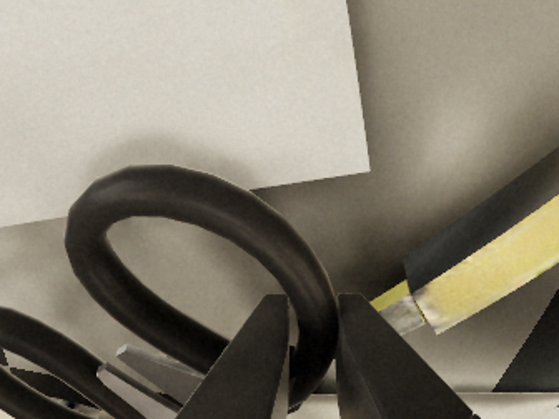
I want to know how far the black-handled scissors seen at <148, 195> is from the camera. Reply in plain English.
Maybe 2.8 inches.
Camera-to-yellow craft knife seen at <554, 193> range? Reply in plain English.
About 3.7 inches from the camera.
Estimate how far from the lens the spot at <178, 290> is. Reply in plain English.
4.8 inches.
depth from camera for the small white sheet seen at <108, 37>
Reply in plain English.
The small white sheet seen at <108, 37> sits about 3.3 inches away.
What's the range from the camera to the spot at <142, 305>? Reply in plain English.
3.4 inches from the camera.
